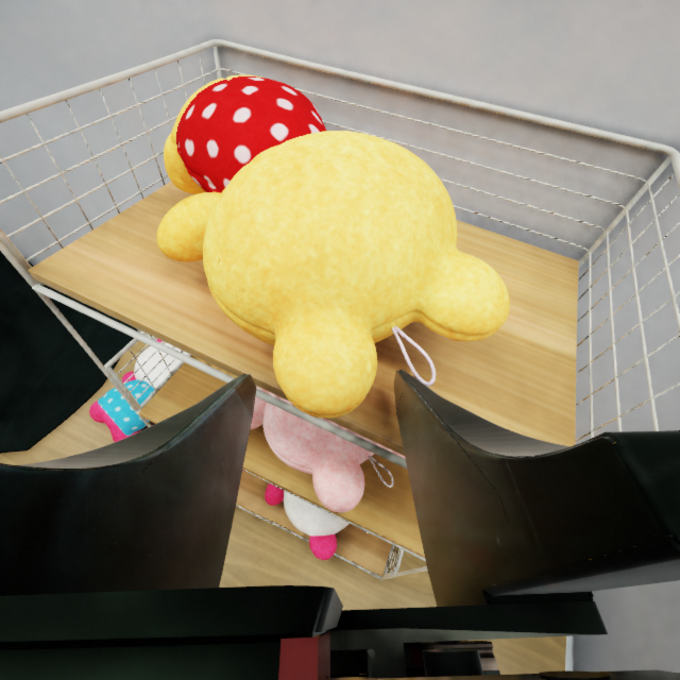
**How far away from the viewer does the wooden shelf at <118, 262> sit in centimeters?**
Looks like 19.6 cm.

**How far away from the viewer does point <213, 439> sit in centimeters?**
Looks like 10.7 cm.

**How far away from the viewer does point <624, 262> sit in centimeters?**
Looks like 24.4 cm.

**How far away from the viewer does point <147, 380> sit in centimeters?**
Looks like 53.7 cm.

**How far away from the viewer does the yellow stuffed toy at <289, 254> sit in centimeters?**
Looks like 11.1 cm.

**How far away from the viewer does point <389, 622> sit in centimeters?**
Looks like 6.4 cm.

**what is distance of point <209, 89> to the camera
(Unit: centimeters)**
It's 17.3 cm away.

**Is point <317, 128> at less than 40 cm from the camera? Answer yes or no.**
yes

